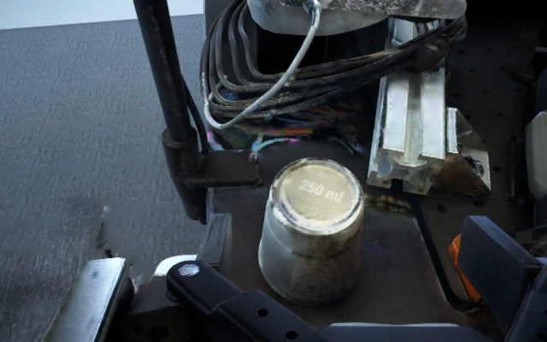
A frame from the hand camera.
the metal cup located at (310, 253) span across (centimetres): 5
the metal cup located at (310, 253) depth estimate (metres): 0.21
